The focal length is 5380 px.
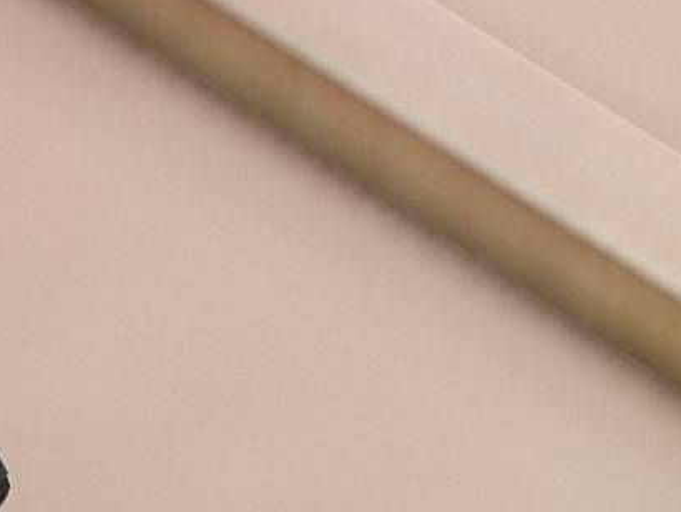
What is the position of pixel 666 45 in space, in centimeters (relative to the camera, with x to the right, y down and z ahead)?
(4.5, -2.9, 74.0)

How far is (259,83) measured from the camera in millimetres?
723

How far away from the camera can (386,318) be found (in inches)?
27.74

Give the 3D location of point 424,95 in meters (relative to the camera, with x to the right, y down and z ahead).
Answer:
(0.011, -0.021, 0.709)

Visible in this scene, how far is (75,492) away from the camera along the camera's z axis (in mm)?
683

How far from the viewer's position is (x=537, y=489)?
2.251ft

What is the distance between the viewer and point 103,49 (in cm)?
73.6

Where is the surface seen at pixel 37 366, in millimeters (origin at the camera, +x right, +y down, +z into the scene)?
(-39, 14, 697)

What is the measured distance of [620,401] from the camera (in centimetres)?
69.6

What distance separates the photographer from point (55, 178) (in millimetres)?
719

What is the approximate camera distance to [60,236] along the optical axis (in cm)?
71.2

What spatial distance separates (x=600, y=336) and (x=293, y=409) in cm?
4.2

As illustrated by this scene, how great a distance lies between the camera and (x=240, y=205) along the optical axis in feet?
2.353
